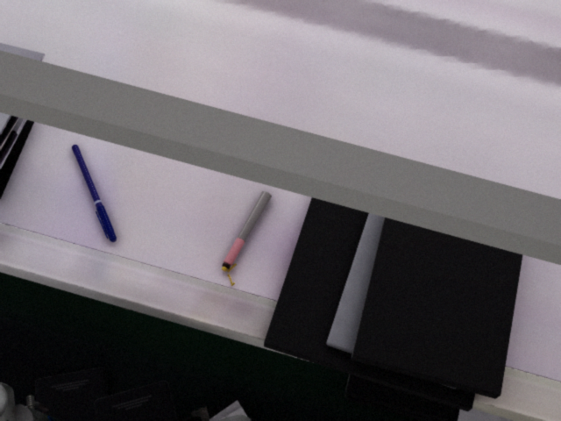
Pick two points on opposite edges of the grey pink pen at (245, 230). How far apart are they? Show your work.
Real span ≈ 11.6 cm
Opposite edges: (225, 271), (266, 192)
Span in the image = √((266 - 225)² + (271 - 192)²) = 89 px
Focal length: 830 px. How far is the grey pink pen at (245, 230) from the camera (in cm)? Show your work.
Distance from the camera = focal length × real span / span in the image = 830 × 11.6 / 89 = 108.2 cm
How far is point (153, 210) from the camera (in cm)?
105.3
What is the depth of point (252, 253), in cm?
103.5
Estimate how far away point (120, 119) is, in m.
0.441
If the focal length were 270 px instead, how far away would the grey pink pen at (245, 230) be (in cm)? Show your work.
Distance from the camera = focal length × real span / span in the image = 270 × 11.6 / 89 = 35.2 cm
